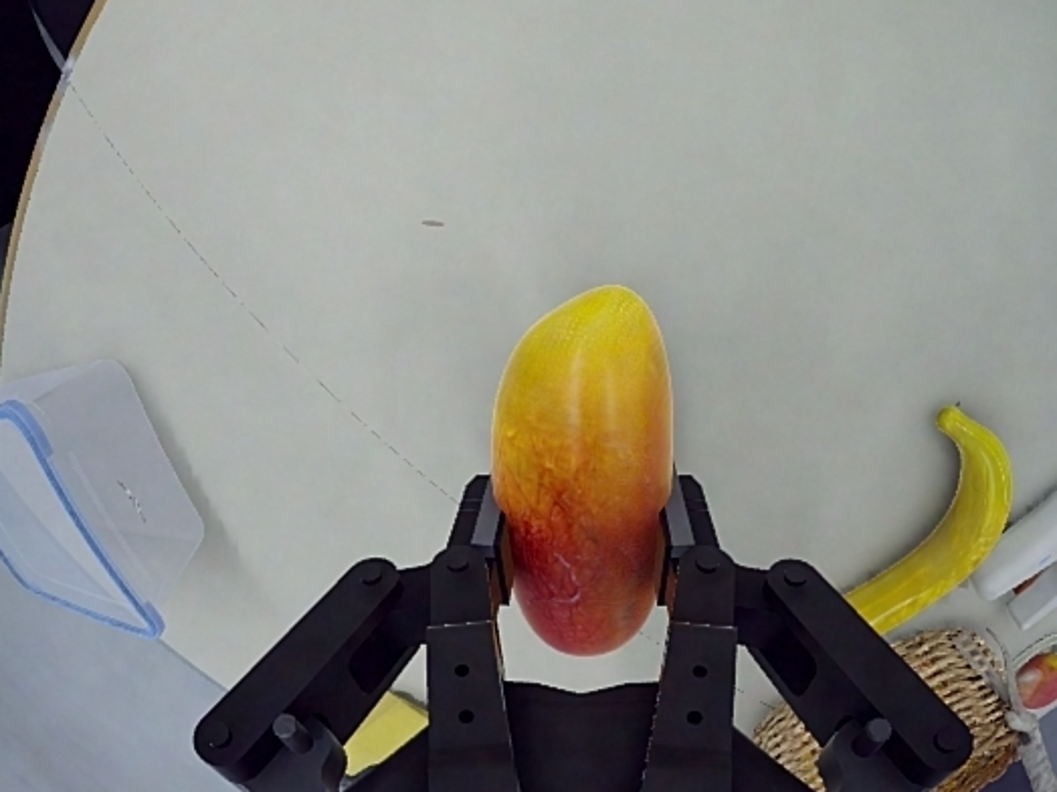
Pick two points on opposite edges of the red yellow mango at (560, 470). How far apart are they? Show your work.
True span ≈ 4.2 cm
Opposite edges: (491, 470), (672, 470)
Span in the image = 672 - 491 = 181 px
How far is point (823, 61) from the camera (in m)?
0.15
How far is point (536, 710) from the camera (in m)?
0.07
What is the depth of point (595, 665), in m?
0.27
